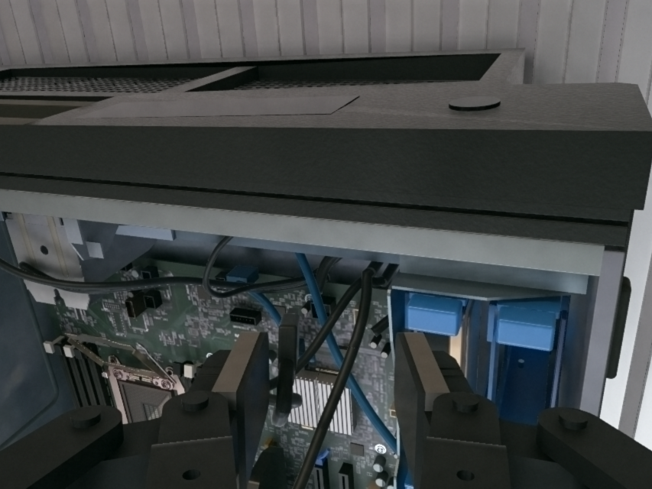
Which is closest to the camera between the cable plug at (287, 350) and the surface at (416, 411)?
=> the surface at (416, 411)
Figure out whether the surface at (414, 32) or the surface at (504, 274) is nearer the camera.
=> the surface at (504, 274)
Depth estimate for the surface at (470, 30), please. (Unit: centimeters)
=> about 31 centimetres
